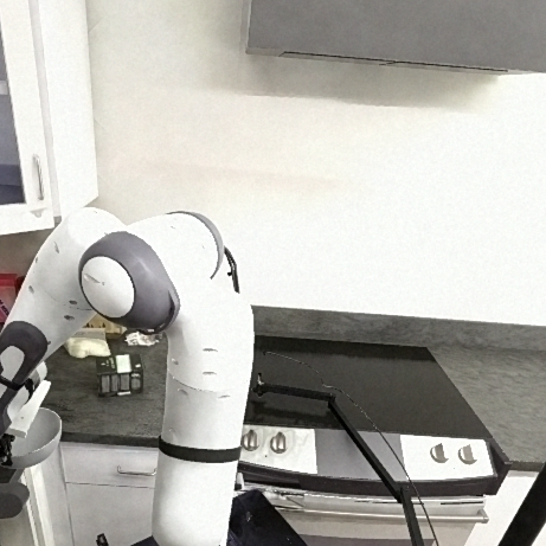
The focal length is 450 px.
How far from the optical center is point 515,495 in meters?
1.305

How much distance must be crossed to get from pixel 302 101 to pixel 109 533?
146.4 centimetres

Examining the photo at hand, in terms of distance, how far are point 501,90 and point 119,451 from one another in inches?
60.89

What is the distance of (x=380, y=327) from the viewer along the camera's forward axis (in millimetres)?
1769

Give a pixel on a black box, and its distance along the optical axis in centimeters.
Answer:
(126,367), 123.2 centimeters

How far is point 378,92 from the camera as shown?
150.1 centimetres

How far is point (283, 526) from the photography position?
991mm

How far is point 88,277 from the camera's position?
1.519ft

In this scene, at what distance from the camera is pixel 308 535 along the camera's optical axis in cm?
120.3

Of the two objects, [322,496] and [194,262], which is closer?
[194,262]

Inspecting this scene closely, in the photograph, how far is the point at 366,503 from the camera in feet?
3.847

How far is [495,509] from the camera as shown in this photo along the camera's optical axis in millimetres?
1322

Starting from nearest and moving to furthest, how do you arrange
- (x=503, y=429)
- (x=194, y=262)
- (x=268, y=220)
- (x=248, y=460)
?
(x=194, y=262), (x=248, y=460), (x=503, y=429), (x=268, y=220)

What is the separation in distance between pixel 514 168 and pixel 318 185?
63.3 centimetres

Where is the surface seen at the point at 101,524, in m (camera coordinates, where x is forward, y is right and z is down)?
(1.241, -0.528, 0.768)

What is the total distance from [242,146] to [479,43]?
0.667 m

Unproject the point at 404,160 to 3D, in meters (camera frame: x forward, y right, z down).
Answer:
(1.579, 0.412, -0.349)

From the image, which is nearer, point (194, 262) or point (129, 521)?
point (194, 262)
